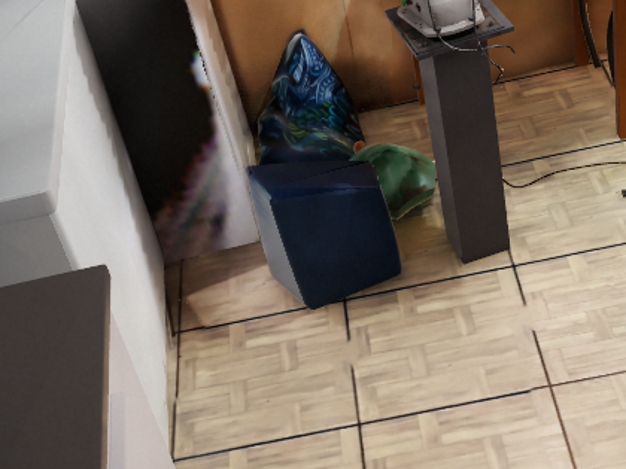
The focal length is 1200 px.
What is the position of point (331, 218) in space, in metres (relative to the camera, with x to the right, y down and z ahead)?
(0.046, -0.041, 2.981)

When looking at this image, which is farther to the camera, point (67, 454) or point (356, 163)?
point (356, 163)

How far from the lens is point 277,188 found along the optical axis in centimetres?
294.3

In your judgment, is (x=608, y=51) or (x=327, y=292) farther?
(x=608, y=51)

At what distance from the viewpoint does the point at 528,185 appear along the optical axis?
3355 millimetres

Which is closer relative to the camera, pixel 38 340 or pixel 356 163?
pixel 38 340

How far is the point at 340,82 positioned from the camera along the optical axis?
3.686 m

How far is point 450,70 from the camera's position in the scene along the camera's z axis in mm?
2782

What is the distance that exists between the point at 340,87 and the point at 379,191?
76.8cm

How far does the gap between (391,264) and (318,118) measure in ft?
2.193

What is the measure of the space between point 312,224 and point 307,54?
836 millimetres

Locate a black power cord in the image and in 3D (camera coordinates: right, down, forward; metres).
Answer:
[623,194], at (0.836, -0.108, 3.218)

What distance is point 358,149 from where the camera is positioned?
350.3 cm

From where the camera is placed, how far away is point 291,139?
3.485 meters

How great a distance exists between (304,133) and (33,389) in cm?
187.5

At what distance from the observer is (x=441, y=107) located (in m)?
2.836

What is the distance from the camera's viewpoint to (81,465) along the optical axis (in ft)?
5.411

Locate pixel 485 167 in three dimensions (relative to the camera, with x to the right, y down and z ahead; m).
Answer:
(0.428, -0.167, 2.975)

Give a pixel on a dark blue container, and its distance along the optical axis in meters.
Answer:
(310, 219), 2.958 meters
